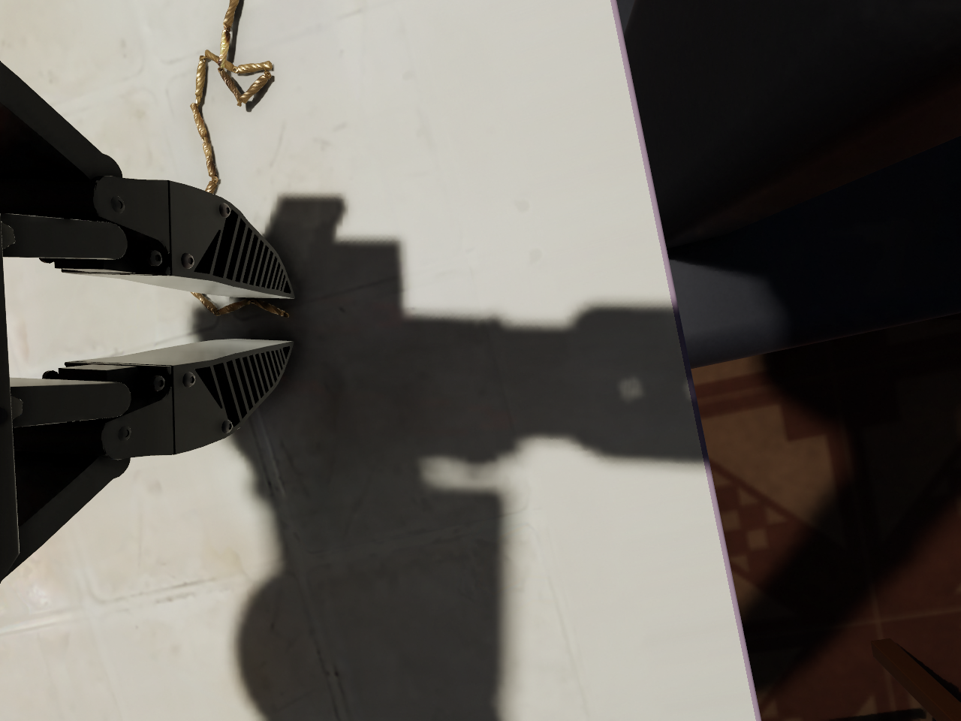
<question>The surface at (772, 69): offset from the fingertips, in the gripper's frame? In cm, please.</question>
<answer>right 19.5 cm, then up 10.0 cm, then forward 4.9 cm</answer>
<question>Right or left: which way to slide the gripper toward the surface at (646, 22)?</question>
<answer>right</answer>
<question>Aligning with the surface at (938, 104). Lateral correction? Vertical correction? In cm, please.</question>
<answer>right 23.8 cm, then up 7.4 cm</answer>
